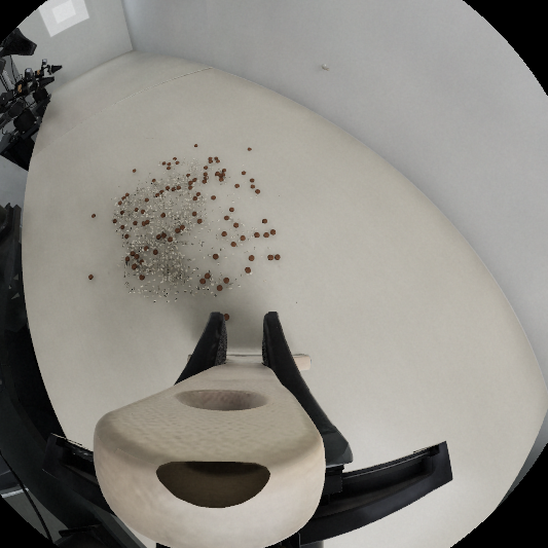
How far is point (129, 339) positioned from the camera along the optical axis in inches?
9.23

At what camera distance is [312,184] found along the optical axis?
0.349 m

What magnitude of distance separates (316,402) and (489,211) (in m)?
0.426

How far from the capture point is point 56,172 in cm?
35.0

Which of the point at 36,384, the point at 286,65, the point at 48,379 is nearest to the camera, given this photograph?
the point at 48,379

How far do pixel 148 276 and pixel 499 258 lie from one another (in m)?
0.570

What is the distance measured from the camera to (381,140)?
0.374 m

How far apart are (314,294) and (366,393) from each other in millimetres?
135

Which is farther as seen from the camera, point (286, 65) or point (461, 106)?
point (286, 65)

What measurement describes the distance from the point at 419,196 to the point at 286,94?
0.407m

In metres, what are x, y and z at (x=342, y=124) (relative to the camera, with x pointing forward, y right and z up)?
(0.421, 0.155, 0.319)

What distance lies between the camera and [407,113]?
0.292 meters

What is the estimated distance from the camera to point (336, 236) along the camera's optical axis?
312 millimetres

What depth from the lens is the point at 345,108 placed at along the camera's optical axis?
1.262 ft

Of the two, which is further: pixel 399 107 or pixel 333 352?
pixel 399 107

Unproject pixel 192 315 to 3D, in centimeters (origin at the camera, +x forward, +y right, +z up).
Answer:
(25.5, -9.3, -4.8)

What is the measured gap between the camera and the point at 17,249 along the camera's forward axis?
0.257m
